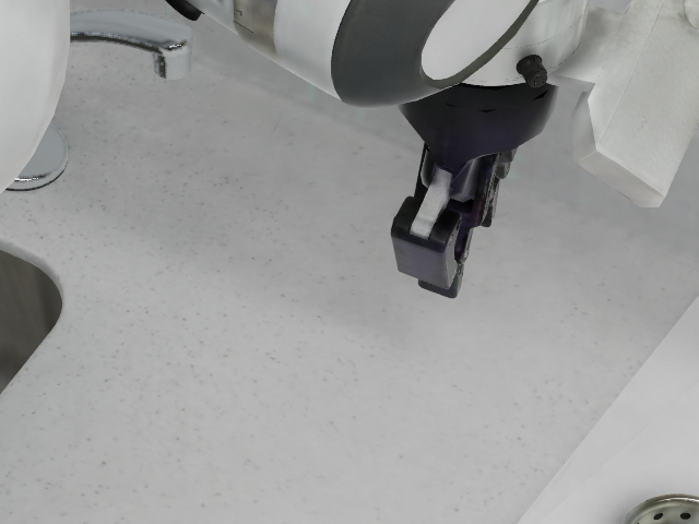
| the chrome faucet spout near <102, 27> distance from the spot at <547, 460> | 343 mm. |
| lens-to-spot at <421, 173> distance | 748 mm. |
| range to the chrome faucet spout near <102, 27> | 895 mm. |
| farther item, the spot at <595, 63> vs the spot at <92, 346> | The spot at <92, 346>. |
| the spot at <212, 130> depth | 1044 mm. |
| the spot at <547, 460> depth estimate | 902 mm. |
